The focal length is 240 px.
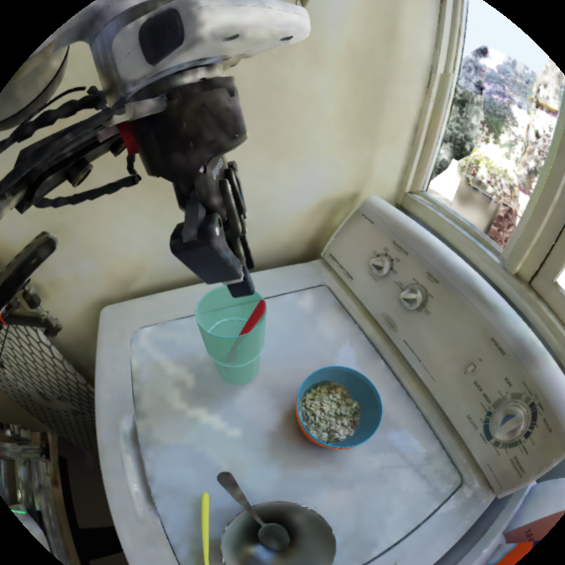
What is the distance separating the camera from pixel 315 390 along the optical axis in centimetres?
31.7

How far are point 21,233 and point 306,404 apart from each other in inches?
25.17

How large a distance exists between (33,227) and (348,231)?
702mm

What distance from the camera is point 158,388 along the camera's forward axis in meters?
0.33

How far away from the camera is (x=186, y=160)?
117 mm

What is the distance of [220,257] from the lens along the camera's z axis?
13.6cm

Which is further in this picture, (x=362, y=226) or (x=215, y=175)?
(x=362, y=226)

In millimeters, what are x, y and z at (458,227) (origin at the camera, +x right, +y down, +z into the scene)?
(460, -150, 511)

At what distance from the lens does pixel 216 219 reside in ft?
0.42

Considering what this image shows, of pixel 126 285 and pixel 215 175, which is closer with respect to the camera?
pixel 215 175

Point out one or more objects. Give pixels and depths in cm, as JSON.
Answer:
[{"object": "large washer dial", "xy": [521, 418], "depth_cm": 18.4}, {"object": "grey spoon", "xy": [271, 536], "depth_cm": 17.7}, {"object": "yellow utensil", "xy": [205, 514], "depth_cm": 18.3}, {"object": "steel bowl", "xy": [258, 562], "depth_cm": 14.4}]

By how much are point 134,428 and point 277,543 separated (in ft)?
0.87

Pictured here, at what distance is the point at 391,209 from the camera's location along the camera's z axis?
49.0 cm

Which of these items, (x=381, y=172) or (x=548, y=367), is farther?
(x=381, y=172)

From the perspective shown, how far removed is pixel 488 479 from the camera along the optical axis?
19.6 cm

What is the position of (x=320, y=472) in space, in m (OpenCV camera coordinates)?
(0.050, 0.254, 0.252)

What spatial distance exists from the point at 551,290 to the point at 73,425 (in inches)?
60.13

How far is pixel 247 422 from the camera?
11.86 inches
